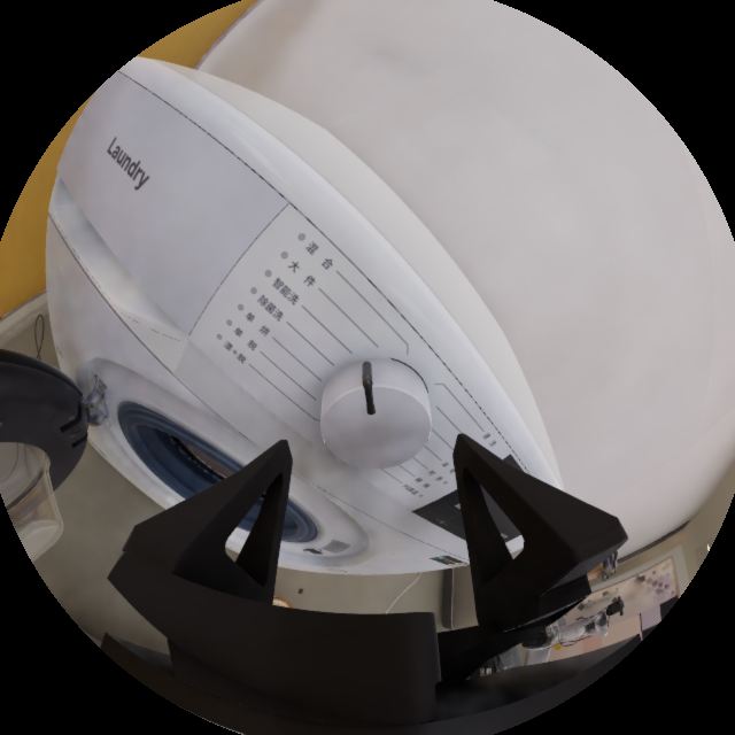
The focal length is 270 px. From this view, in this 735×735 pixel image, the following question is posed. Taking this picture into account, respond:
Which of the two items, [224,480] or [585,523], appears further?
[224,480]

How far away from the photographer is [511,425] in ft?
0.49

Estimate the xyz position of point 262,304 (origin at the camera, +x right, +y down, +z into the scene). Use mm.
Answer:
(-47, -28, 112)

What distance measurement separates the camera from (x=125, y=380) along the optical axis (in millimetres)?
186

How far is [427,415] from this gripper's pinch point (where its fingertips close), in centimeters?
2.9

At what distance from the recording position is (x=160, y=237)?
0.305 feet

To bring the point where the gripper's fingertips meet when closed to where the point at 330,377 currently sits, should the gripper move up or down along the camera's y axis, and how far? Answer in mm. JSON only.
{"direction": "up", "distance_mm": 31}

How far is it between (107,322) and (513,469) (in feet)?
0.80

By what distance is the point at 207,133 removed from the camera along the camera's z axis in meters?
0.07

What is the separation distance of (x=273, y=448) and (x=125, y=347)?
143mm

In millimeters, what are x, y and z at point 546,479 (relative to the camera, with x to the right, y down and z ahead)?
(153, 96, 179)

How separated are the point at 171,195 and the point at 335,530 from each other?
0.34 m

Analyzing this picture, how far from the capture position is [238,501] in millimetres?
64

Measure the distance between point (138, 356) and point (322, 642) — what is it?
7.50 inches

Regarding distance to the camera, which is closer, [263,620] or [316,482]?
[263,620]

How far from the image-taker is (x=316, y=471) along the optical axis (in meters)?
0.17

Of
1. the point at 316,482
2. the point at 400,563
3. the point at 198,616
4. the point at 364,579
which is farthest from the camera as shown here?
the point at 364,579

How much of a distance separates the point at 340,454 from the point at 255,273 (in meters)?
0.09

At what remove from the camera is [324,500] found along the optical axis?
22.2 cm

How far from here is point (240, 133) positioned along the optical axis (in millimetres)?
77

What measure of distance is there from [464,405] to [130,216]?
0.21 meters

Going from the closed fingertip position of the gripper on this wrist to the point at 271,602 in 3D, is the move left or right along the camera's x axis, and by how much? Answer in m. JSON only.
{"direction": "left", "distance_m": 0.039}

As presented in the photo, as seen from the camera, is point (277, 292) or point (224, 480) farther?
point (277, 292)

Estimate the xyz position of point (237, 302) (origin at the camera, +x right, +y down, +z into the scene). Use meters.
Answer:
(-0.060, -0.030, 0.111)

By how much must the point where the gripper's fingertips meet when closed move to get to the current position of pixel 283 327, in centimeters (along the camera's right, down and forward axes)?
(-4.0, -5.3, 0.5)

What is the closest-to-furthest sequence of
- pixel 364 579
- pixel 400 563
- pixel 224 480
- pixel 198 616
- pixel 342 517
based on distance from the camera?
1. pixel 198 616
2. pixel 224 480
3. pixel 342 517
4. pixel 400 563
5. pixel 364 579

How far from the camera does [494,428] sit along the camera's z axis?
0.15 metres
